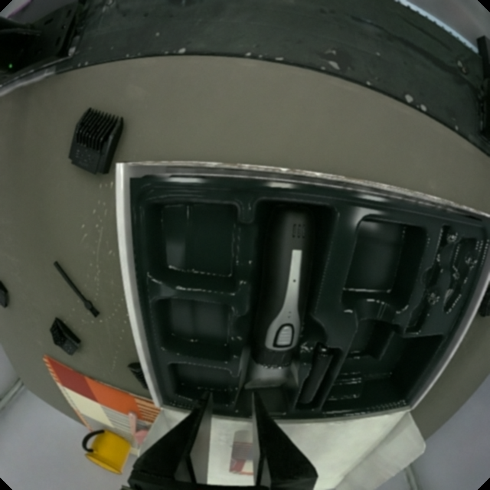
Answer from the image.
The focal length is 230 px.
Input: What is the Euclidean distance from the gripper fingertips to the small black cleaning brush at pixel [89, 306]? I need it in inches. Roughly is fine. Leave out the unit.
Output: 7
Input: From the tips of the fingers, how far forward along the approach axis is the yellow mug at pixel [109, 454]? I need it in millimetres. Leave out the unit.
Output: 152
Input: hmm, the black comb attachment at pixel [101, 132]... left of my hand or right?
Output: left
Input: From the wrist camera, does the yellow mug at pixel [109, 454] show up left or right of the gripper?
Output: left
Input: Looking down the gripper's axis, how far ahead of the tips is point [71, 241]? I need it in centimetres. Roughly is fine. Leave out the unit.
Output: 6
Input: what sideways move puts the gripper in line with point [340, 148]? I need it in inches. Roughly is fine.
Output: 3 to the right
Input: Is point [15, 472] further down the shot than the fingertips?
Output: yes
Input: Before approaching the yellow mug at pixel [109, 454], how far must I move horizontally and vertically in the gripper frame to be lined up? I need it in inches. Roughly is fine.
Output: 11 to the left; 12 down
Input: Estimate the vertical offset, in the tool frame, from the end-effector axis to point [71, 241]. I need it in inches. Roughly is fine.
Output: 5 up
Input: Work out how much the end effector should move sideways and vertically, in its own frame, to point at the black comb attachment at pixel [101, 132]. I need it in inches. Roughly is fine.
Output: 4 to the left; 8 up
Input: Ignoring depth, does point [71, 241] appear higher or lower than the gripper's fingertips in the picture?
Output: higher
